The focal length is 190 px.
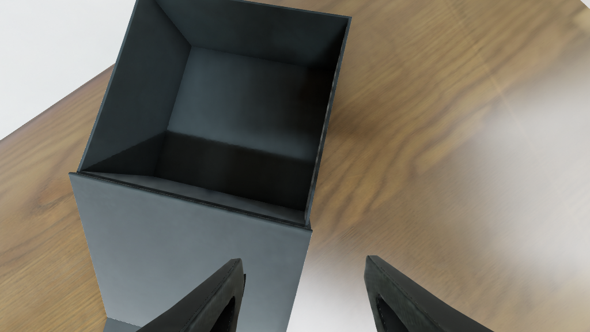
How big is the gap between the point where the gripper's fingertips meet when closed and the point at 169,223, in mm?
129

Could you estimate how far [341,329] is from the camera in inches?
8.13

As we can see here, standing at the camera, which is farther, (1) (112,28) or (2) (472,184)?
(1) (112,28)

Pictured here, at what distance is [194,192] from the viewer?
18.0 cm

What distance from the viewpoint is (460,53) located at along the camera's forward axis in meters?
0.236

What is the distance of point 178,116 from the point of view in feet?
0.780

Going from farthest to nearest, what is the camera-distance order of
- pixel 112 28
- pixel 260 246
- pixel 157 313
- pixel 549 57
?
pixel 112 28 > pixel 549 57 > pixel 157 313 > pixel 260 246

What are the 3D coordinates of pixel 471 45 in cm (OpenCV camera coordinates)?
(22.0, -15.0, 23.7)

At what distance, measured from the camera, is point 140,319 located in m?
0.208

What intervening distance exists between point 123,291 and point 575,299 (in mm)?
475

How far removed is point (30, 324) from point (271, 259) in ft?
1.043

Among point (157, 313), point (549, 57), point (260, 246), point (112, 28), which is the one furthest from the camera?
point (112, 28)

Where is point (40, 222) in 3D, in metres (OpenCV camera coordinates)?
(-0.317, 0.070, 0.235)

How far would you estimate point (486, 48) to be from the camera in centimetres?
23.5

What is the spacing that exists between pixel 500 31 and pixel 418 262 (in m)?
0.302

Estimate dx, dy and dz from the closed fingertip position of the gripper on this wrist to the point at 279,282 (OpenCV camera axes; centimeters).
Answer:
(-1.7, 5.4, 7.7)

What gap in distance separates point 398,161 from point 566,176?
18.6 cm

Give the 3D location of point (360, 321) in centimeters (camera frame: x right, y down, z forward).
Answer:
(7.2, 17.0, 20.7)

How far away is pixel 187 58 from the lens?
24.6 centimetres

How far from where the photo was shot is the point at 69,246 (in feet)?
0.753

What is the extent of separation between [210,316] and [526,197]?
32.8cm

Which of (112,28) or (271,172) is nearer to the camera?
(271,172)

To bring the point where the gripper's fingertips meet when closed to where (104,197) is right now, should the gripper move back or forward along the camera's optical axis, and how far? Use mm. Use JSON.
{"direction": "forward", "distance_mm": 72}

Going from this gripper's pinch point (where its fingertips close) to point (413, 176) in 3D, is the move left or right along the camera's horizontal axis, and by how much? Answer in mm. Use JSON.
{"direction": "right", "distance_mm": 136}

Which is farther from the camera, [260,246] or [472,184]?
[472,184]

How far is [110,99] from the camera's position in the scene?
0.545 ft

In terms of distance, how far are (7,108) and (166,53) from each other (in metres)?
0.290
